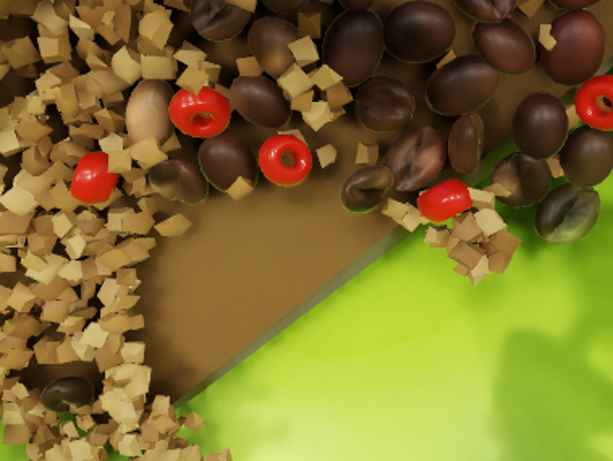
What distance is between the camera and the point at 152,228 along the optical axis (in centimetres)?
14.1

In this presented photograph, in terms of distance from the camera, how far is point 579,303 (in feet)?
0.506

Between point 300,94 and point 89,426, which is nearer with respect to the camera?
point 300,94

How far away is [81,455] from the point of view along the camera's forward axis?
15.7 centimetres

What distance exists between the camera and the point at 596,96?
0.388ft

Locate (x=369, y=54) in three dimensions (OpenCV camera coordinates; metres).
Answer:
(0.008, -0.022, 0.119)

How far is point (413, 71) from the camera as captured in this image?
0.126m

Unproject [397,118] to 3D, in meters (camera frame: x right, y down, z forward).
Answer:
(0.012, -0.015, 0.123)

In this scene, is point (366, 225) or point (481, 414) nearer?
point (366, 225)

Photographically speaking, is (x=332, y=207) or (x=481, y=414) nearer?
(x=332, y=207)

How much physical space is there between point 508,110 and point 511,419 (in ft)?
0.202

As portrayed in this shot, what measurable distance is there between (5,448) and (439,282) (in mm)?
78

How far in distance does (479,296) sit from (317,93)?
53mm

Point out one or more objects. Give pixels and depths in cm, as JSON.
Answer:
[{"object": "red bead", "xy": [450, 203], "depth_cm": 12.4}]

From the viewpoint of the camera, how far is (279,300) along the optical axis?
0.149 m

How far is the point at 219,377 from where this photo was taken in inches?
6.58

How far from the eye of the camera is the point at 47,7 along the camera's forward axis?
12.2 centimetres
